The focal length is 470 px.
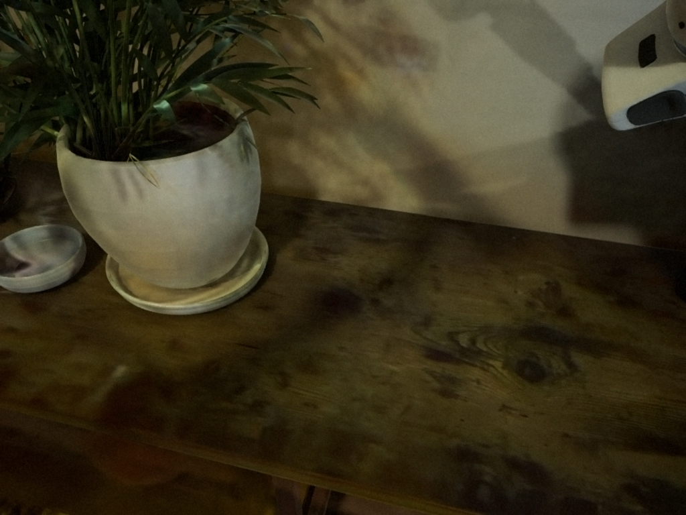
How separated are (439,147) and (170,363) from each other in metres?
0.38

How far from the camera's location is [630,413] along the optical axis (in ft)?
1.25

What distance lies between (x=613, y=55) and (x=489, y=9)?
0.19 m

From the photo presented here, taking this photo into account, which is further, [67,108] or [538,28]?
[538,28]

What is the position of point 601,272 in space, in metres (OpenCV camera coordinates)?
(0.281, 0.016, 0.514)

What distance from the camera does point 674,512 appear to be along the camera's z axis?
1.057 feet

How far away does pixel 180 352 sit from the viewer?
423 mm

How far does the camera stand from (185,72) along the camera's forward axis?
32.9cm

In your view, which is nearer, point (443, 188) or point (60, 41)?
point (60, 41)

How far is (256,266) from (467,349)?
0.23m

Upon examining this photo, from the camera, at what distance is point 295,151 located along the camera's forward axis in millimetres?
611

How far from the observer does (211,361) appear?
1.362 ft

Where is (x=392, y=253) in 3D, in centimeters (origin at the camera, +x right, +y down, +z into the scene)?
(5.6, -0.4, 53.4)

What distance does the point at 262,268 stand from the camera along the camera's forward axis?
482mm

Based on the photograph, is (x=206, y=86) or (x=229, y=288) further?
(x=229, y=288)

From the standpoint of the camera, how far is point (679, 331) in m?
0.45

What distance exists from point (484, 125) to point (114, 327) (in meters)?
0.44
